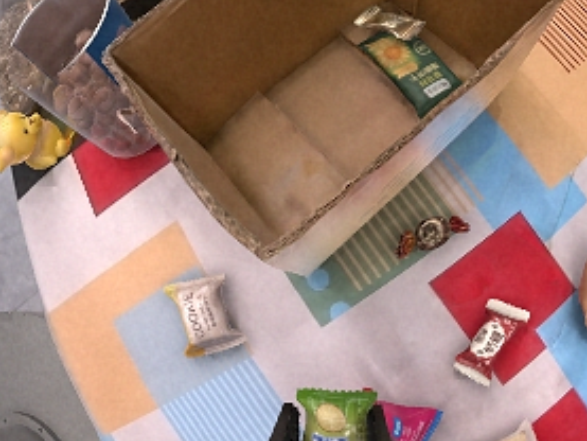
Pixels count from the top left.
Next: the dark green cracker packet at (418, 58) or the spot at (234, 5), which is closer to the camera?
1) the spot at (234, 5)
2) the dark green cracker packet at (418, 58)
1
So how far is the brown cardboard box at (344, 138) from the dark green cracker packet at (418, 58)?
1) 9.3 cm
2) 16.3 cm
1
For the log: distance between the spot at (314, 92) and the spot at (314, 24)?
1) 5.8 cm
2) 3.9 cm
1
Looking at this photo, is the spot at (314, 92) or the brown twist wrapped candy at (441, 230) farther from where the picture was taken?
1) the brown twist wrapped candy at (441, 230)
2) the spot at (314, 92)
2
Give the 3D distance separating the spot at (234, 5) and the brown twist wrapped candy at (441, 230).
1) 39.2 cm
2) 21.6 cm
2
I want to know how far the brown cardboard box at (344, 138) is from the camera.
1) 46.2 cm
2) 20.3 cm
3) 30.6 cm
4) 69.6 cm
3
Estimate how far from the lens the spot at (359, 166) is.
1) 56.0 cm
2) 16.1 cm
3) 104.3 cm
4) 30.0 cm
4
